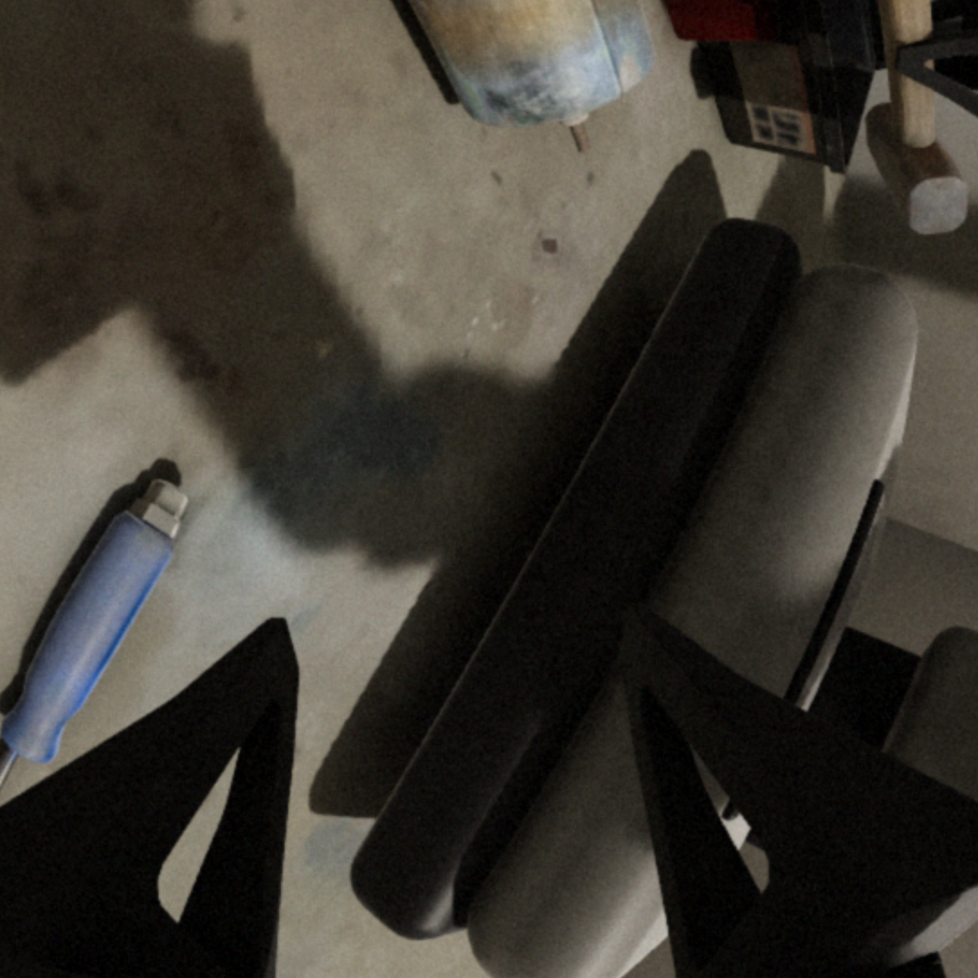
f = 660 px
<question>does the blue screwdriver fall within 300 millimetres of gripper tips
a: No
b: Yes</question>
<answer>b</answer>
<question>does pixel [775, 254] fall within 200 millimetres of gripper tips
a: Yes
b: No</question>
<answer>b</answer>
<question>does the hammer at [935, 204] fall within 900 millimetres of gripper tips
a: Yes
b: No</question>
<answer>a</answer>
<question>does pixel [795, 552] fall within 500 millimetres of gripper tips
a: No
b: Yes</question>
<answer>b</answer>
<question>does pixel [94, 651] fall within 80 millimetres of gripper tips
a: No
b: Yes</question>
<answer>a</answer>
